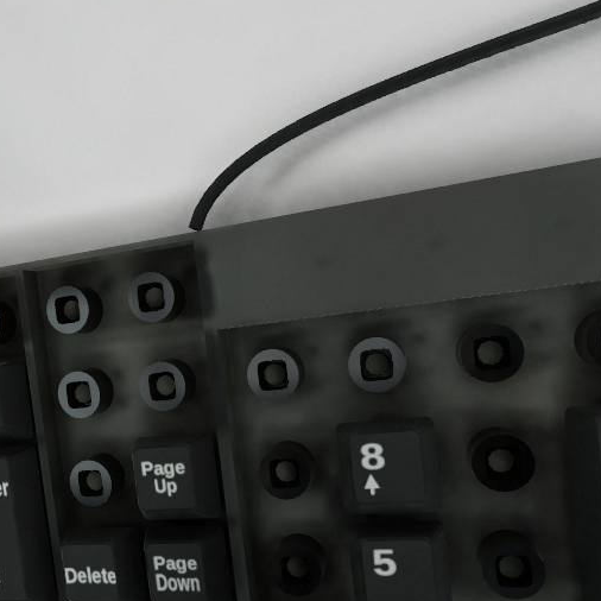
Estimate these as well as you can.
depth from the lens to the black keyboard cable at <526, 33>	12 centimetres
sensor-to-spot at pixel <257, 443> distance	12 centimetres
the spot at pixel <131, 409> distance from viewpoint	13 centimetres
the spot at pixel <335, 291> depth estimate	12 centimetres
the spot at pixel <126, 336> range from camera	13 centimetres
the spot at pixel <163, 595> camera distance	11 centimetres
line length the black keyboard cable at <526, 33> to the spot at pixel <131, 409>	11 centimetres
